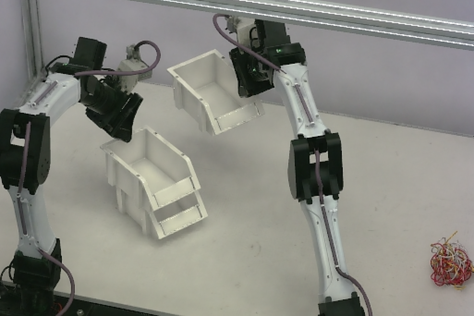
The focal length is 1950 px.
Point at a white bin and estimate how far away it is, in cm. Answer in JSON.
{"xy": [139, 177], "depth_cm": 387.0}
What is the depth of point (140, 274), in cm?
388.2
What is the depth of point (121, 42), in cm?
439.6
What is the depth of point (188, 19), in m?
4.30
